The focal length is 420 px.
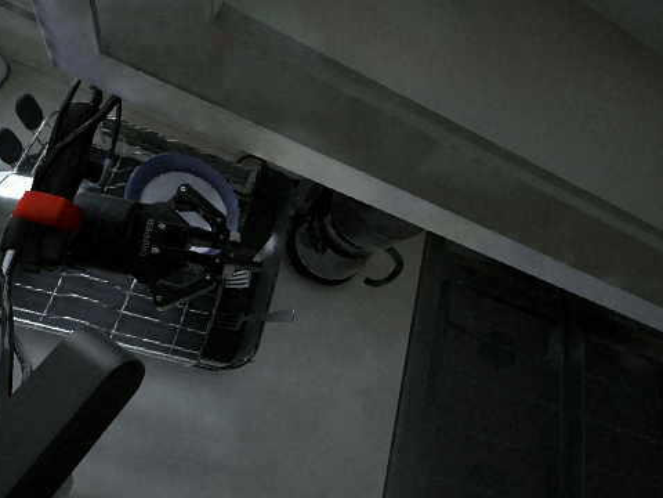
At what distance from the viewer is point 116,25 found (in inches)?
9.15

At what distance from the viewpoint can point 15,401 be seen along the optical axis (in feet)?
0.60

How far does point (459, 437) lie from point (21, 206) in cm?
78.3

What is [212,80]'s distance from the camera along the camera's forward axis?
0.828 ft

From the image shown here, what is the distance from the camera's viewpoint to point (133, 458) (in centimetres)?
62.0

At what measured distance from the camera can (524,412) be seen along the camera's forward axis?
86.9 cm

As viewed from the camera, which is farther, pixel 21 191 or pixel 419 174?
pixel 21 191

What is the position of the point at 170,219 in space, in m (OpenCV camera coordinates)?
(-0.159, -0.029, 0.424)

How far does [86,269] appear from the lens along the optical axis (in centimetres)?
39.7

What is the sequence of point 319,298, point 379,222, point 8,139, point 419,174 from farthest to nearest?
point 319,298 > point 8,139 > point 379,222 > point 419,174

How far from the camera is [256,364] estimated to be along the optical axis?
720 millimetres

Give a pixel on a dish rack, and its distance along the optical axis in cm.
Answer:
(178,360), 57.0 cm

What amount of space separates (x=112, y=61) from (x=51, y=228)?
133mm

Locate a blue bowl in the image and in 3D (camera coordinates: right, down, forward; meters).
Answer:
[149,170], at (-0.274, -0.118, 0.647)

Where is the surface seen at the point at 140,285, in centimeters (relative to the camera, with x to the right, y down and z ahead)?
(-30.1, 5.8, 67.5)

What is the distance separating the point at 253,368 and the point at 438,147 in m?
0.57

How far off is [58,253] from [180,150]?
0.41 m

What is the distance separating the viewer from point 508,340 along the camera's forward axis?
2.924 feet

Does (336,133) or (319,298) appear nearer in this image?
(336,133)
